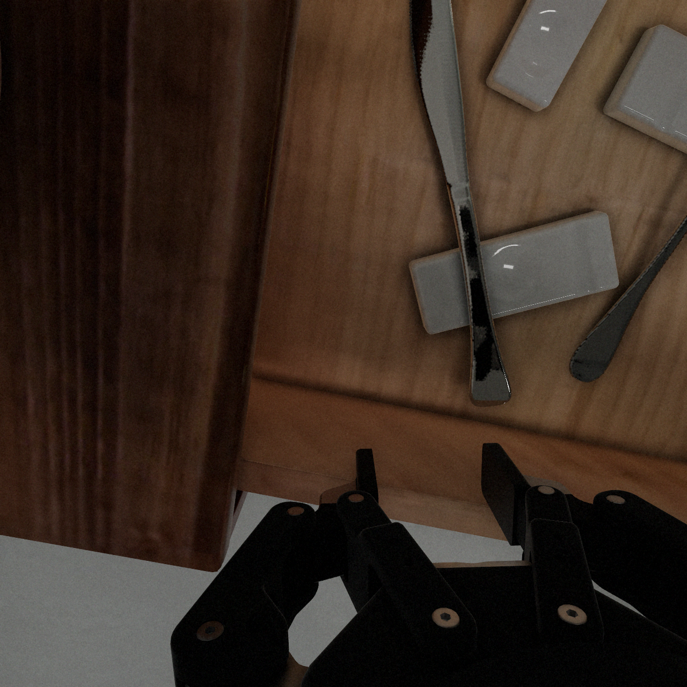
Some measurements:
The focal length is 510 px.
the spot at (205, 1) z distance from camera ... 147mm
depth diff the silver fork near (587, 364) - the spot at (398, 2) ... 47mm
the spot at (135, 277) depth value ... 173mm
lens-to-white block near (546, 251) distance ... 252mm
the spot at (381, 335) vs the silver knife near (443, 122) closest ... the silver knife near (443, 122)
